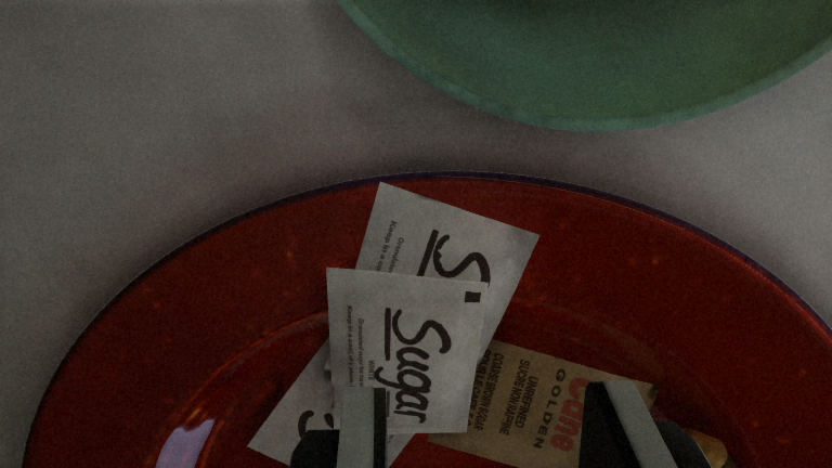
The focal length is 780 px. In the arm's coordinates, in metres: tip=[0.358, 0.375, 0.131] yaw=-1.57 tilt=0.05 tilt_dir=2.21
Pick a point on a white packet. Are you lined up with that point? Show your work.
White packet: at (439, 335)
Where the gripper would land: (475, 235)
Gap right in the image ≈ -0.008 m
Gap up in the image ≈ -0.029 m
Image right, in the arm's axes = (cos(yaw), sin(yaw)) = (cos(-1.57), sin(-1.57)) = (0.001, -1.000)
Image up, in the arm's axes = (-sin(yaw), cos(yaw)) = (1.000, 0.001)
Move = gap right × image right + gap up × image up = -0.008 × (0.001, -1.000) + (-0.029) × (1.000, 0.001) = (-0.029, 0.008) m
New position = tip + move = (0.358, 0.375) + (-0.029, 0.008) = (0.329, 0.383) m
Distance to move = √((-0.029)² + 0.008²) = 0.030 m
Lined up (within 0.02 m)? 0.030 ≥ 0.02, so no
